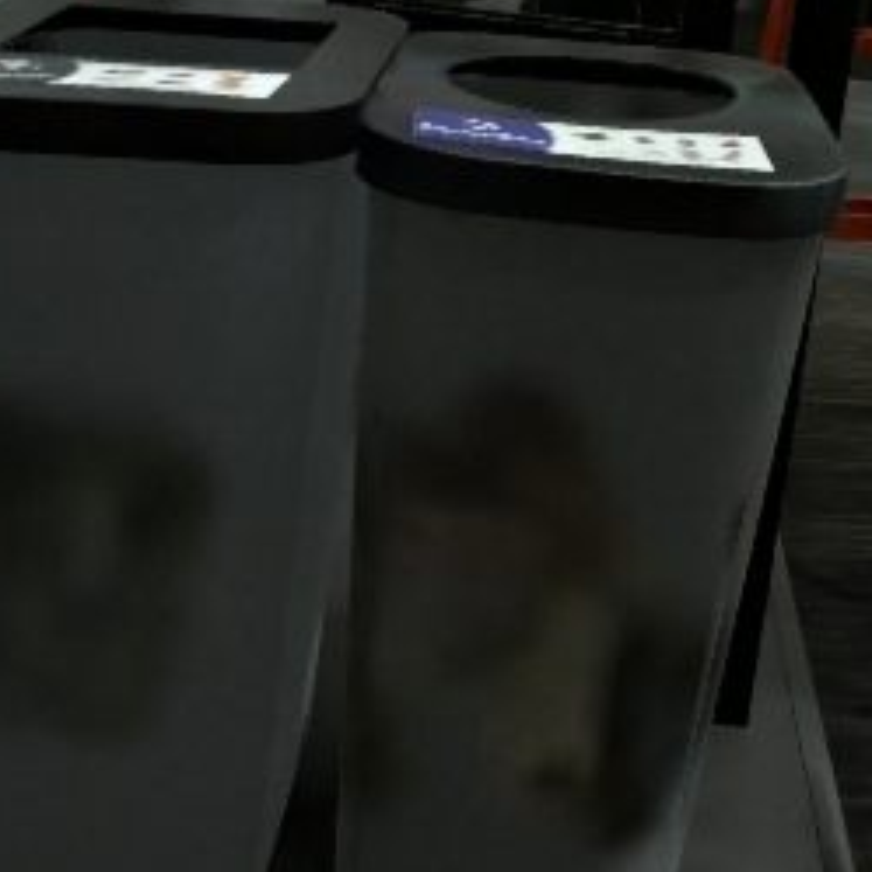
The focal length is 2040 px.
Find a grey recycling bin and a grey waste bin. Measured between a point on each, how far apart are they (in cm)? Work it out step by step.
Grey recycling bin: at (569, 474), depth ≈ 117.0 cm
Grey waste bin: at (96, 719), depth ≈ 124.1 cm
Difference across the image ≈ 32.9 cm
Depth difference = 124.1 - 117.0 = 7.1 cm
Distance = √(difference across the image² + depth difference²) = √(32.9² + 7.1²) = 33.7 cm
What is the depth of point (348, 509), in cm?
201.2
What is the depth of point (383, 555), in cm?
119.0
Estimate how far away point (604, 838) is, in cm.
123.7
